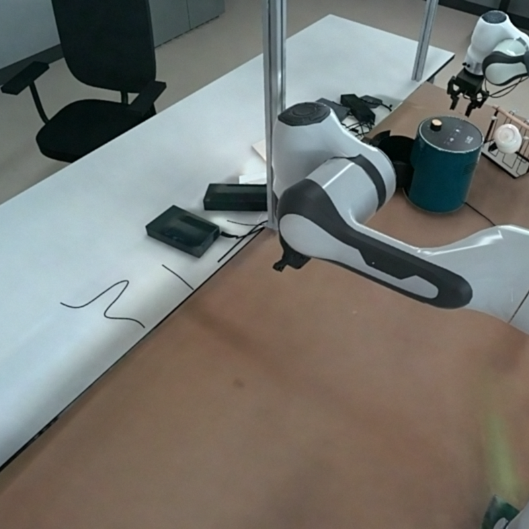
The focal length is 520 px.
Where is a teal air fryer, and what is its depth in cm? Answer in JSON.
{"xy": [435, 157], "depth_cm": 163.5}
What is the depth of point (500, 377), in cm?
137.4
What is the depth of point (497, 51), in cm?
146.5
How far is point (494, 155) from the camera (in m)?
2.047
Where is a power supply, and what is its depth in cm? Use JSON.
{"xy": [229, 192], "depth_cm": 176.1}
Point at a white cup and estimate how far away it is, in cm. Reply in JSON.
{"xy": [507, 137], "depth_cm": 191.1}
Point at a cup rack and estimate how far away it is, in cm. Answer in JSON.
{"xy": [517, 166], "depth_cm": 202.4}
